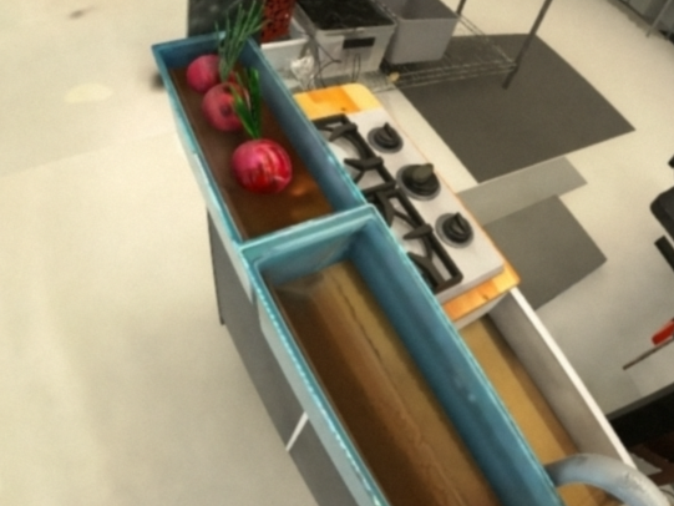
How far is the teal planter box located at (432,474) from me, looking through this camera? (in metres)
It's about 0.273 m away.
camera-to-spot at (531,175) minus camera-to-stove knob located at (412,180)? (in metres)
I'd say 0.973 m.
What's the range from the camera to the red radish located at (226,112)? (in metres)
0.368 m.
